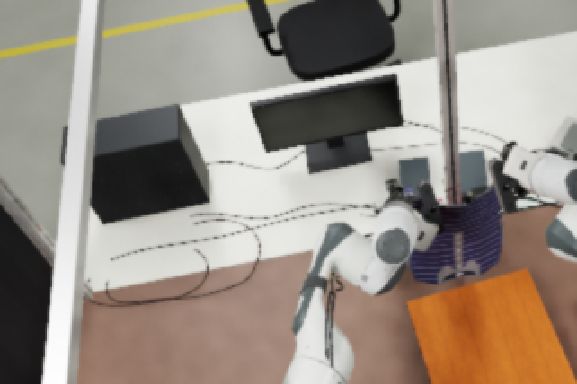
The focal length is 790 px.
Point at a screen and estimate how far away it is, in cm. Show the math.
Location: (374, 108)
Edge pixels: (262, 141), (402, 113)
Size in the image = sqrt((402 - 262)^2 + (141 - 113)^2) = 143 px
Actual size ≈ 46.6 cm
Depth = focal length * actual size / size in the image = 790 * 46.6 / 143 = 257.4 cm
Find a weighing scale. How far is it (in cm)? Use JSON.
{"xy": [558, 139], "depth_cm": 260.8}
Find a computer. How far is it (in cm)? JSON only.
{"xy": [155, 158], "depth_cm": 243.1}
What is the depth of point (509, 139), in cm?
267.2
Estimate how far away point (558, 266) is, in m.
2.360
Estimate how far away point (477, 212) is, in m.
2.040
